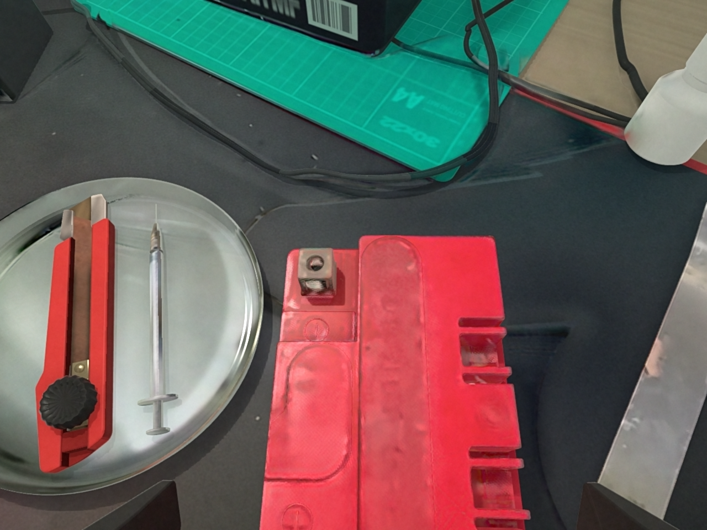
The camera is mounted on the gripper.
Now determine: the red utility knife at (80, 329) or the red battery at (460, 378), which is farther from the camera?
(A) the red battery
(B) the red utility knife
(B) the red utility knife
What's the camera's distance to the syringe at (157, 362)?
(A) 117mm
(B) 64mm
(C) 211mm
(C) 211mm
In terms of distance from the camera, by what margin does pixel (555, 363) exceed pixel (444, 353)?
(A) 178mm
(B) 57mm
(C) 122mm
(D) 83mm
(D) 83mm
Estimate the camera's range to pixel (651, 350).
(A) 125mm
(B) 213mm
(B) 213mm
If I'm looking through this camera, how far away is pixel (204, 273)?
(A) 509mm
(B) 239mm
(B) 239mm
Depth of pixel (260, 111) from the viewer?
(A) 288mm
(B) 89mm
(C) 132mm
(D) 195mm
(A) 288mm
